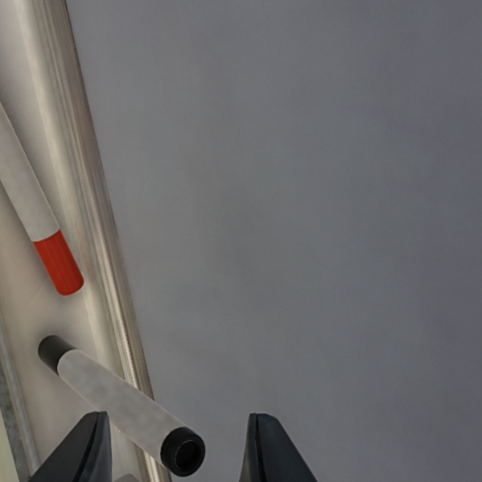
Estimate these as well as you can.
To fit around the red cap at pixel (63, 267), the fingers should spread 1 cm.
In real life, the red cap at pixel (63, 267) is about 2 cm long.
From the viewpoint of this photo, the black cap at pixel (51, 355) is 21 cm away.
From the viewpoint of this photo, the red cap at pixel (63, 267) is 22 cm away.
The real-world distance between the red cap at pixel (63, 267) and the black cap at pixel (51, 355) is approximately 3 cm.
